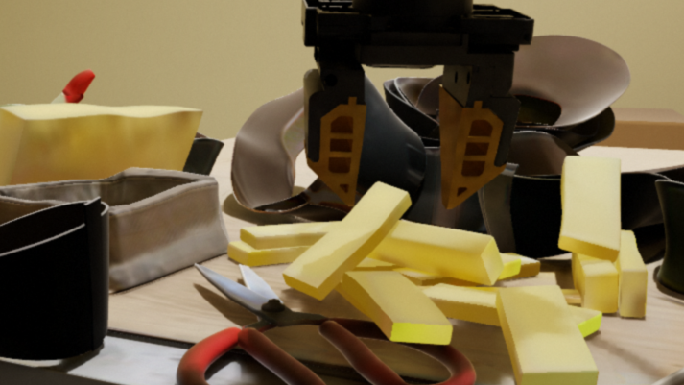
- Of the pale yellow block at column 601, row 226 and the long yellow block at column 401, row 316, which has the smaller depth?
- the long yellow block
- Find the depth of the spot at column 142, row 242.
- approximately 55.0 cm
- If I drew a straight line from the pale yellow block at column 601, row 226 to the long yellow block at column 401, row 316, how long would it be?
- approximately 16.8 cm
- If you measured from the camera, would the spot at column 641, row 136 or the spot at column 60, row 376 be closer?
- the spot at column 60, row 376
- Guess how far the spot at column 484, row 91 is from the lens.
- approximately 43.5 cm
